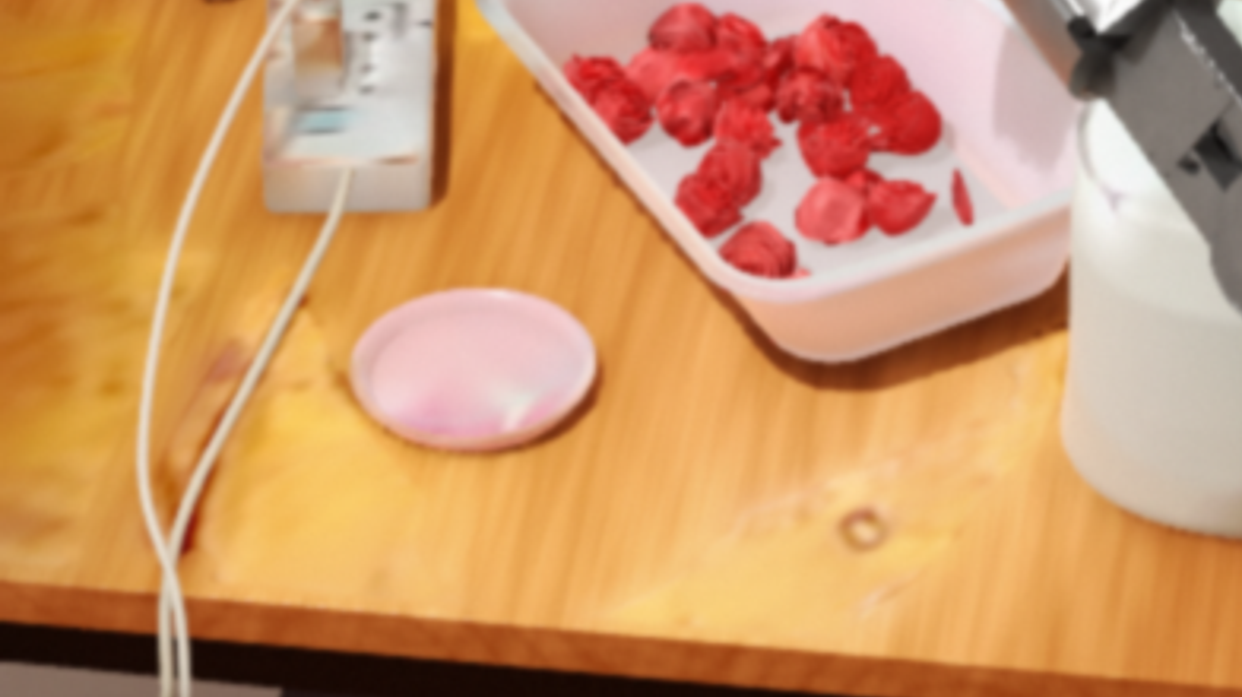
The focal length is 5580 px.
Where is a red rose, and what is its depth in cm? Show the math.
Location: (746, 172)
Edges: (708, 149), (760, 190)
Apparent span = √((760 - 708)² + (190 - 149)²) = 66 px
Actual span ≈ 3.0 cm
Distance = focal length × actual span / apparent span = 5580 × 3.0 / 66 = 253.6 cm
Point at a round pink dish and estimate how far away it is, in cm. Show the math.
Location: (511, 365)
Edges: (348, 369), (594, 369)
Apparent span = 594 - 348 = 246 px
Actual span ≈ 10.6 cm
Distance = focal length × actual span / apparent span = 5580 × 10.6 / 246 = 240.4 cm
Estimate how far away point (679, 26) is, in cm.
256.2
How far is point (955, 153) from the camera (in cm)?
253.2
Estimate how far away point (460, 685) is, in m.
2.395
